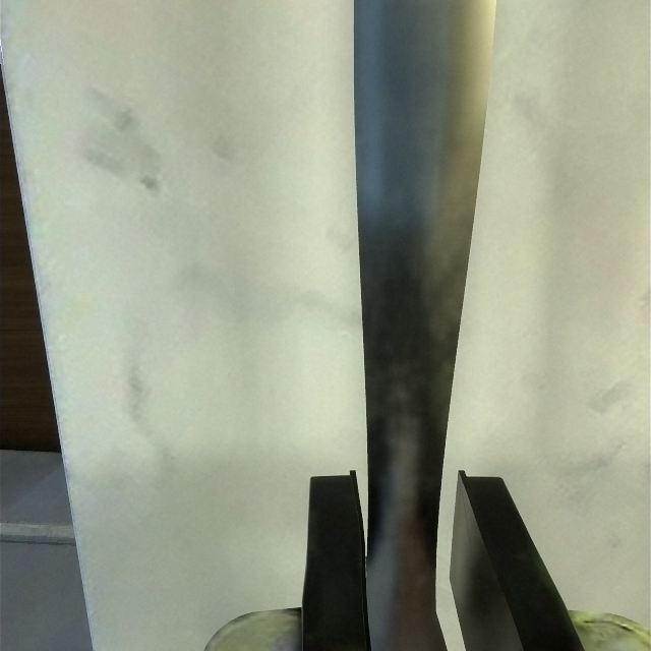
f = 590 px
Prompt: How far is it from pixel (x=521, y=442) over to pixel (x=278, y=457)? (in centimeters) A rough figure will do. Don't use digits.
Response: Six centimetres

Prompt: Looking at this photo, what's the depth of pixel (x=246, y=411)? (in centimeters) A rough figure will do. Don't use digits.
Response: Thirteen centimetres

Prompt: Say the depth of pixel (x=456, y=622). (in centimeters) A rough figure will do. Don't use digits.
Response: Fifteen centimetres

